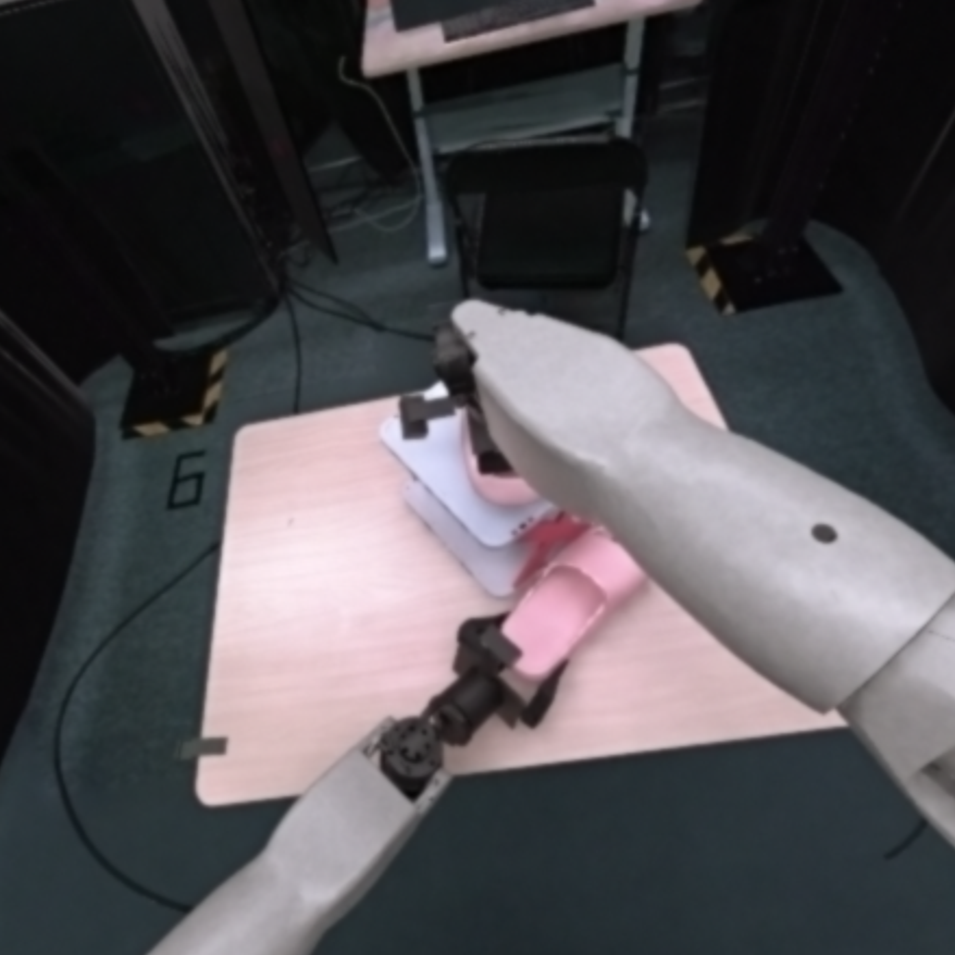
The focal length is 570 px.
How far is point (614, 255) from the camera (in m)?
1.33
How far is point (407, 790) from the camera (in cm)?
59.7
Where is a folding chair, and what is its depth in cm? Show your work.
Position in the image: (573, 227)
Edges: (452, 212), (637, 242)
Apparent size = sqrt((637 - 452)^2 + (242 - 212)^2) = 187 px
Physical size ≈ 45.9 cm
Distance from the camera = focal length * physical size / apparent size = 570 * 45.9 / 187 = 139.9 cm
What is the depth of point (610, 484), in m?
0.33
